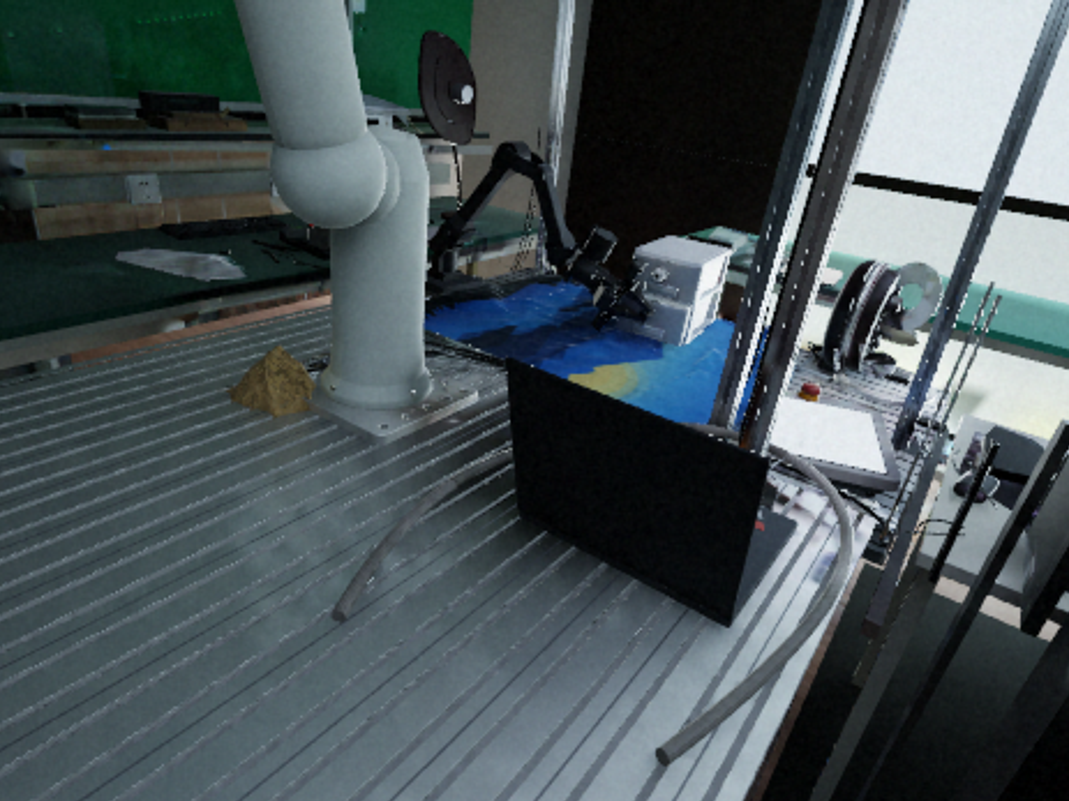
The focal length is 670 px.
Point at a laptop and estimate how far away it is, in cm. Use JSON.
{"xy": [705, 559], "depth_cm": 63.6}
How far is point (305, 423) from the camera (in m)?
0.953
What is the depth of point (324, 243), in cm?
197.0
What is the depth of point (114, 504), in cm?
74.9
